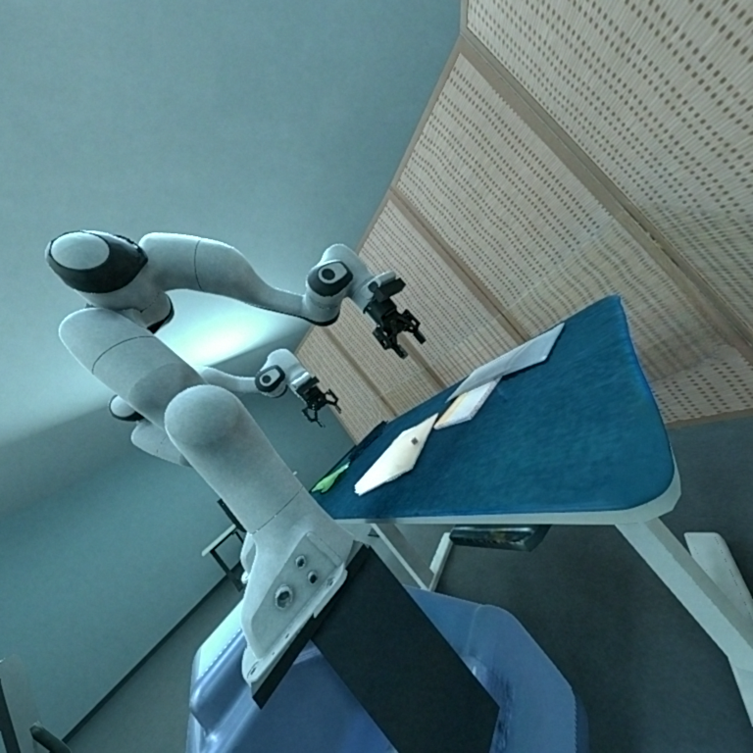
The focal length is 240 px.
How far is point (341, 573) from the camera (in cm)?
37.3
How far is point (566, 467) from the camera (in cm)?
27.0
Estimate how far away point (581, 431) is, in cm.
29.8
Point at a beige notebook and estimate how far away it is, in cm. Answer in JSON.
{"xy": [390, 465], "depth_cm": 70.0}
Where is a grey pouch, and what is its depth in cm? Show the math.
Pixel: (525, 359)
Opposite edges: (451, 396), (555, 340)
Span in the image = √((555 − 451)² + (396 − 340)²) = 118 px
Physical span ≈ 33.6 cm
Distance = focal length × physical span / span in the image = 240 × 33.6 / 118 = 68.3 cm
